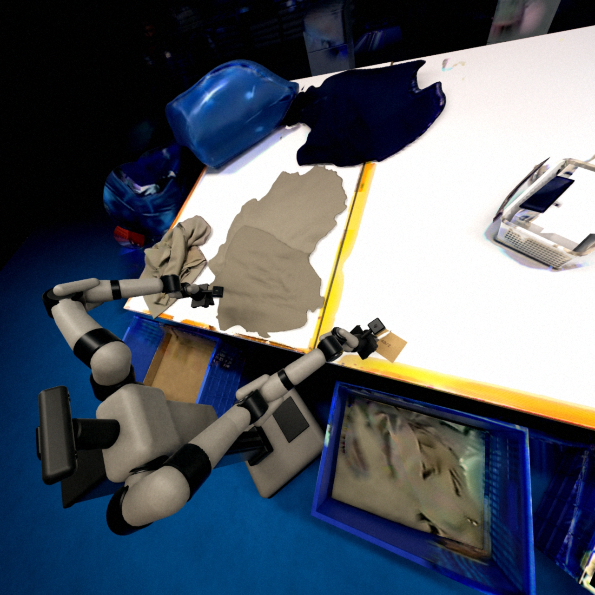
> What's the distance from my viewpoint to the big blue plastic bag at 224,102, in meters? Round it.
Roughly 1.5 m from the viewpoint.
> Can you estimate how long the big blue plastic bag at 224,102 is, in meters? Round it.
I'd guess 0.8 m.
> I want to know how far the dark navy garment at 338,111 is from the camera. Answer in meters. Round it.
The depth is 1.4 m.
